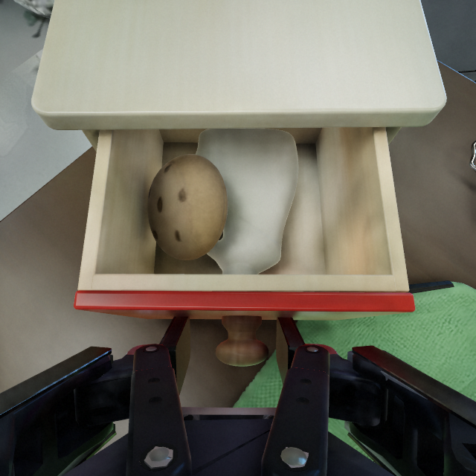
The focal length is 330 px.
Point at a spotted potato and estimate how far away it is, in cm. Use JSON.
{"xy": [186, 216], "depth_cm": 15.4}
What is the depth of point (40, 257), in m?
0.213
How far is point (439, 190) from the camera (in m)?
0.233
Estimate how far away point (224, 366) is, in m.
0.193
